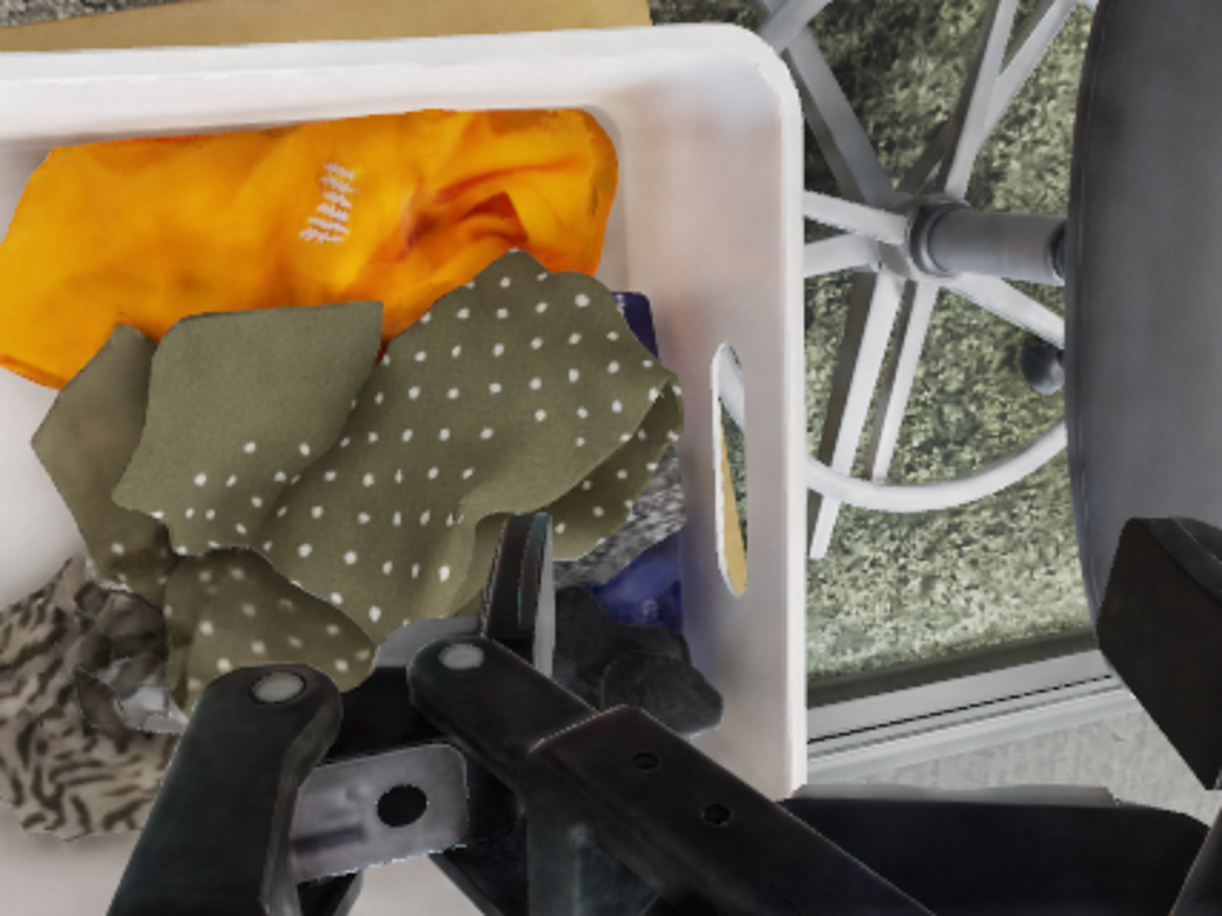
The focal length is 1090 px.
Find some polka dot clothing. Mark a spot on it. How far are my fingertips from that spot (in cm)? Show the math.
Where the fingertips would meet: pixel (817, 537), depth ≈ 17.3 cm
Polka dot clothing: pixel (253, 459), depth ≈ 38.9 cm
Forward = object depth − fingertip depth = 38.9 − 17.3 = 21.6 cm
Right of the fingertips ≈ -16.0 cm
Down from the fingertips ≈ -4.0 cm
Distance = √(forward² + right² + down²) = √(21.6² + (-16.0)² + (-4.0)²) = 27.2 cm
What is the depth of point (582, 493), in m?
0.409
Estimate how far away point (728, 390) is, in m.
0.974
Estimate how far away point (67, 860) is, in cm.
44.2
